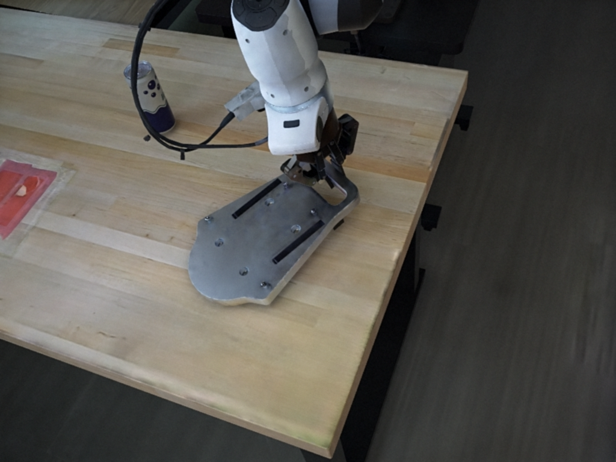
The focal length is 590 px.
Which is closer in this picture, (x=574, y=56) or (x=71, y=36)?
(x=71, y=36)

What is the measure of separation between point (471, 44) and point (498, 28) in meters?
0.144

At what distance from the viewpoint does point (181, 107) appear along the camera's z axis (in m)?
1.157

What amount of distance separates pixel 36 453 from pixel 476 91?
182.6cm

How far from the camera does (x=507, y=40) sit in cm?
228.8

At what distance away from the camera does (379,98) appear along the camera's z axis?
3.605ft

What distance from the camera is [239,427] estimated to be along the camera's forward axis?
4.956 feet

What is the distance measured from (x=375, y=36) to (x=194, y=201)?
1.662ft

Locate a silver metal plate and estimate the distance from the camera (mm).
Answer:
(278, 212), 906 mm

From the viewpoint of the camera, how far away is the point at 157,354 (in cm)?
83.8

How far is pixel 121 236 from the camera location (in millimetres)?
979

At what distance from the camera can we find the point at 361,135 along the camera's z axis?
1046 mm

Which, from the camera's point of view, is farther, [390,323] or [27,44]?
[390,323]

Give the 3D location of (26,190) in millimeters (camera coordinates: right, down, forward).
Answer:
(-514, -73, 1069)

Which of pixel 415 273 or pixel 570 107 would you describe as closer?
pixel 415 273

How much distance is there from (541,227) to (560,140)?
0.378 m

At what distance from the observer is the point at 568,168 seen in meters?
1.875

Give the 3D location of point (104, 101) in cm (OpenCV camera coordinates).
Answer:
(-41.7, -26.4, 120.0)
